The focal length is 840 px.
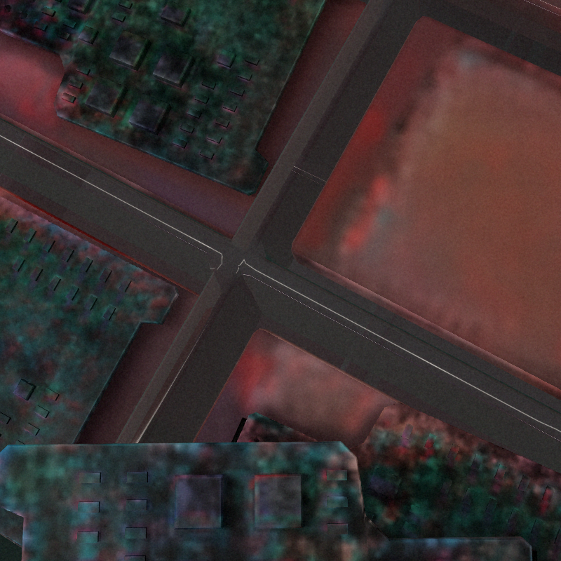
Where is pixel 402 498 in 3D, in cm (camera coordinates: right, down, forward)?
(2.2, 3.9, 14.9)

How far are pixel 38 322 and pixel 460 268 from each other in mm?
82

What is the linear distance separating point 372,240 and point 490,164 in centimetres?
2.8

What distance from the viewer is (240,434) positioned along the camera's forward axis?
0.154m

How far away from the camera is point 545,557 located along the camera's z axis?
145 millimetres

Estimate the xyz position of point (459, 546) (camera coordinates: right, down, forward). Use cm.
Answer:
(2.3, 3.4, 10.7)

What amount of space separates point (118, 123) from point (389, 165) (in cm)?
5.5

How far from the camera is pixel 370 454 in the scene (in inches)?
5.94

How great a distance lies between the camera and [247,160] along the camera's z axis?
0.538 ft

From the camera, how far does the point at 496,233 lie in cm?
16.3

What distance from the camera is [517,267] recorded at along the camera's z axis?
161 millimetres

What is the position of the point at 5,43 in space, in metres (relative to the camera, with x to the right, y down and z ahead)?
(-0.060, -0.051, 0.181)

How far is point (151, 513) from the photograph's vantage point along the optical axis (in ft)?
0.353

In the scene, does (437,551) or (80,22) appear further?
(80,22)

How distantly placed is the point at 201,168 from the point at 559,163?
7.1cm

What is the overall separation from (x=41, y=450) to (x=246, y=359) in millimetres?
60

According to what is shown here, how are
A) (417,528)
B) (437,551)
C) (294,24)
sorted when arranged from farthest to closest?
(294,24) > (417,528) > (437,551)

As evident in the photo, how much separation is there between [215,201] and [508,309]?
2.43 inches

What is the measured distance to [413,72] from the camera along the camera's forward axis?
0.171 metres

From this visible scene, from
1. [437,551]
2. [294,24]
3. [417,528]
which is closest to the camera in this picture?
[437,551]

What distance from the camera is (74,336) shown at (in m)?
0.160

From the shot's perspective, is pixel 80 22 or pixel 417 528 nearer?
pixel 417 528

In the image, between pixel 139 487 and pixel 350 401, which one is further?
pixel 350 401
